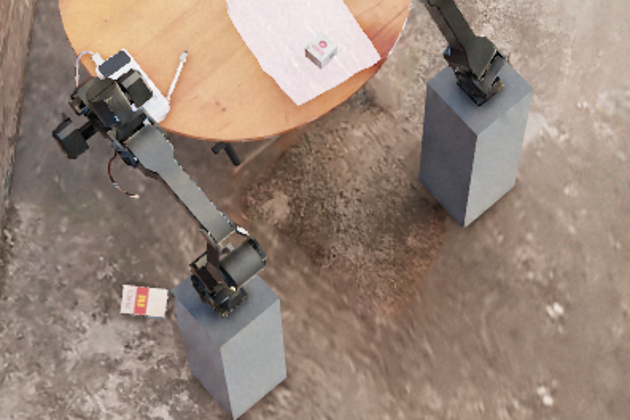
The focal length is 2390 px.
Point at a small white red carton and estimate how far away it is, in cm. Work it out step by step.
Location: (140, 306)
Endpoints: (122, 299), (166, 304)
Apparent span = sqrt((166 - 122)**2 + (304 - 299)**2) = 44 px
True span ~ 9.2 cm
Distance = focal length * true span / apparent span = 2390 * 9.2 / 44 = 499.7 cm
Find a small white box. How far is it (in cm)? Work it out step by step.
Location: (317, 51)
Endpoints: (310, 61), (332, 39)
Apparent span = sqrt((332 - 310)**2 + (61 - 39)**2) = 31 px
True span ~ 5.9 cm
Distance = focal length * true span / apparent span = 2390 * 5.9 / 31 = 454.9 cm
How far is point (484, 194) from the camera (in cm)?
482.2
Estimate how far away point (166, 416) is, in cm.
482.5
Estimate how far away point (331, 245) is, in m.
4.927
